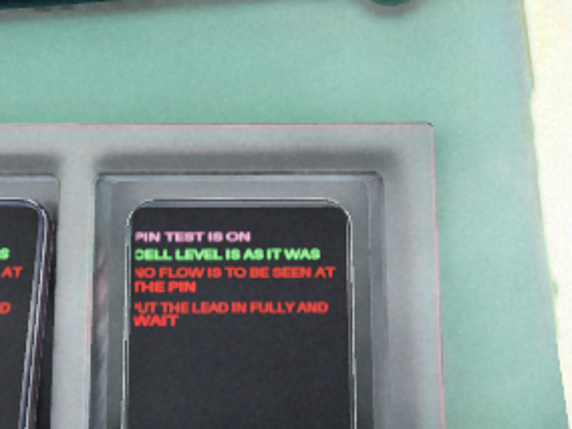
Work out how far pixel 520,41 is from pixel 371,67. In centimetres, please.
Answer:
Going straight from pixel 520,41 to pixel 371,67 covers 5.6 cm.
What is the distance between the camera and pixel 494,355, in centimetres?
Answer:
The distance from the camera to pixel 494,355 comes out to 15.9 cm.
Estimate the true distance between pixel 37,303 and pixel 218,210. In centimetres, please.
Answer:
Straight-line distance, pixel 37,303 to pixel 218,210: 6.4 cm.
